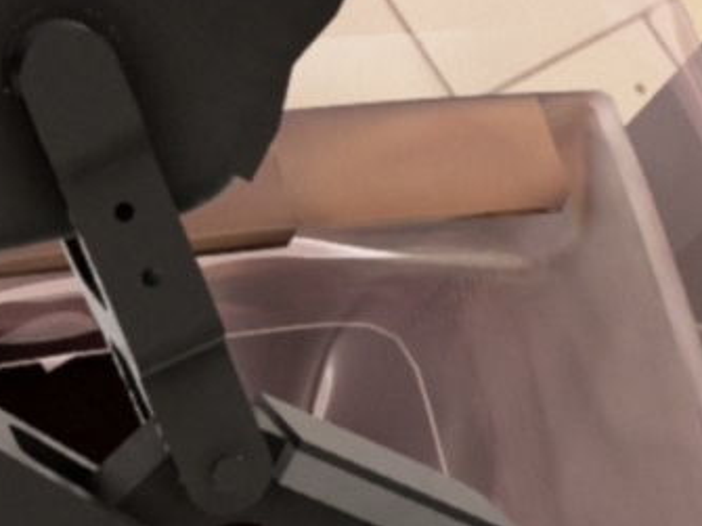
how far is it the spot at pixel x=357, y=474 to the spot at pixel x=110, y=114
Give it in mm.
=> distance from the spot at pixel x=357, y=474 to the spot at pixel x=110, y=114 is roughly 62 mm
What depth would a depth sensor at the camera report for the spot at pixel x=49, y=480? Give it in mm.
=> The depth of the spot at pixel x=49, y=480 is 257 mm.
Checking: how far is the spot at pixel x=40, y=166 from my camera right now? Give it in mm.
=> By my estimate, the spot at pixel x=40, y=166 is 248 mm from the camera.
Please report the distance between the lens and the spot at pixel x=133, y=409. Give it in mm.
=> From the viewpoint of this photo, the spot at pixel x=133, y=409 is 629 mm away.
Can you estimate how far the spot at pixel x=204, y=112 is from the spot at pixel x=40, y=166? Give it in mm.
=> Going straight from the spot at pixel x=40, y=166 to the spot at pixel x=204, y=112 covers 21 mm.
Estimate, in the real 3D scene, the distance from the spot at pixel x=49, y=480 to the spot at pixel x=1, y=89. Give it in mm.
=> A straight line from the spot at pixel x=49, y=480 to the spot at pixel x=1, y=89 would be 50 mm long.
What's the range from the camera to the spot at pixel x=1, y=89? Give it in mm.
=> From the lens, the spot at pixel x=1, y=89 is about 244 mm away.
